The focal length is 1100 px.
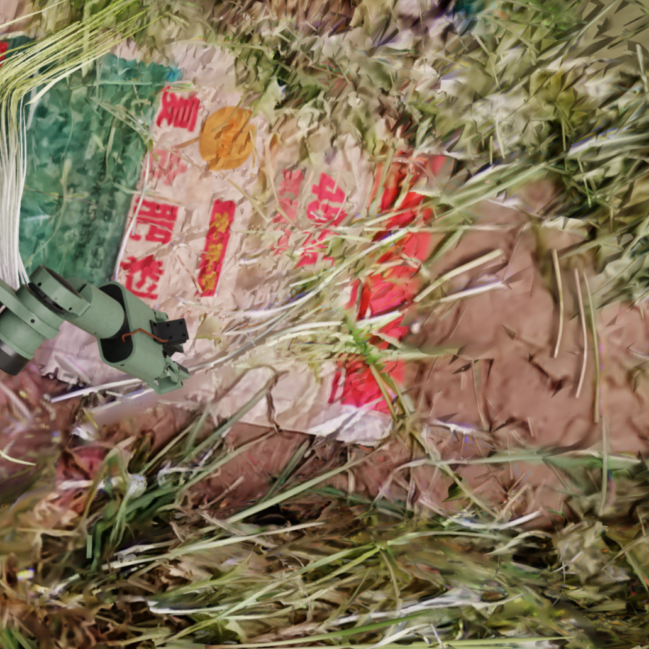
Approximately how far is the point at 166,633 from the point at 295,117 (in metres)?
0.765

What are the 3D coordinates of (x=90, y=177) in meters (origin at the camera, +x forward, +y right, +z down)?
(1.553, -0.333, -0.209)

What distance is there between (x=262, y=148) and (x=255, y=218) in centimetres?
11.2

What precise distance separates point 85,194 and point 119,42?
254 mm

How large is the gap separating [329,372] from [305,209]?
240 millimetres

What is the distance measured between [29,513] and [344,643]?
1.291 feet

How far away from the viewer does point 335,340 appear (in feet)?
4.880

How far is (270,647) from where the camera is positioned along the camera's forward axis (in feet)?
3.841

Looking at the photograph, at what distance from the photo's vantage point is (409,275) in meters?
1.530

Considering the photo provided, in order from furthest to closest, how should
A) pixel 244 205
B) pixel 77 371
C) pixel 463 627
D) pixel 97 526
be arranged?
pixel 244 205 > pixel 77 371 > pixel 97 526 > pixel 463 627

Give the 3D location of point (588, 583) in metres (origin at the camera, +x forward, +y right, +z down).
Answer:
(1.371, 0.326, 0.321)

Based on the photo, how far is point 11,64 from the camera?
5.152 ft

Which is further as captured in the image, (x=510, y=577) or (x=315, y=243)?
(x=315, y=243)

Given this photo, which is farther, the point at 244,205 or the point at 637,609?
the point at 244,205

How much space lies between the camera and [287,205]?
155.1 centimetres

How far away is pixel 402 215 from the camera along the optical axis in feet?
5.086

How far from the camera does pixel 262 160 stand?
157.6 cm

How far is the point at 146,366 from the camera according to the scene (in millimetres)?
1255

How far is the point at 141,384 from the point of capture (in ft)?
4.797

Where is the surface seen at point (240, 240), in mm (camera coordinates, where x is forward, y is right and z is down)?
(1543, -118, -118)

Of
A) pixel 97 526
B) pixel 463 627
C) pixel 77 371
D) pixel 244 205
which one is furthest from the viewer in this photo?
pixel 244 205

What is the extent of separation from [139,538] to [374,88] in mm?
736

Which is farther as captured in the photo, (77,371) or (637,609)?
(77,371)
